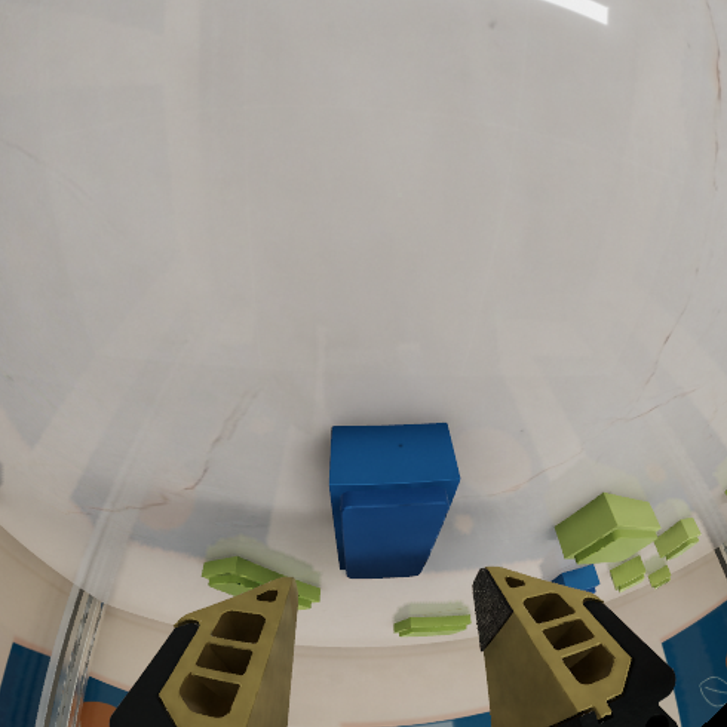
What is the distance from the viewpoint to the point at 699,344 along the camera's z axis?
89 millimetres

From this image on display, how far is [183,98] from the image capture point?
0.157 ft

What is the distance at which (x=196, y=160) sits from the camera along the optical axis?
56mm

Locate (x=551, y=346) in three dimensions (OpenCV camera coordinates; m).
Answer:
(0.048, -0.003, 0.086)

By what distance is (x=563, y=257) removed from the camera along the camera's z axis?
0.070 meters

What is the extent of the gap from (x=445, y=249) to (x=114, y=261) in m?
0.072

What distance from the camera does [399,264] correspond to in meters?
0.071

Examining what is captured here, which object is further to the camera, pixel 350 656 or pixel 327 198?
pixel 350 656

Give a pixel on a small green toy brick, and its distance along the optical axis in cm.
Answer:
[674,539], 20.6 cm

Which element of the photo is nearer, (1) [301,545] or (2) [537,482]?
(2) [537,482]

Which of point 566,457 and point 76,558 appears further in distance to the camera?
point 76,558

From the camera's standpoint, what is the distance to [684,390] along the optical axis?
0.339 ft

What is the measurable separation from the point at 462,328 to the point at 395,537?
6.0 cm

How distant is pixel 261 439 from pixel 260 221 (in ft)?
0.211

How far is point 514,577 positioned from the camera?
90mm

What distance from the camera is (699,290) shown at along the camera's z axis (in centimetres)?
7.6

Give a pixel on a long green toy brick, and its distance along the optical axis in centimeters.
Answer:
[604, 524], 13.3 centimeters

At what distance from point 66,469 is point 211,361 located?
116mm

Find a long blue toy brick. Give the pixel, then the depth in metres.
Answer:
(401, 488), 0.087 metres

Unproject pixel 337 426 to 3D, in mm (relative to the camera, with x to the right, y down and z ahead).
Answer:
(-7, 17, 99)
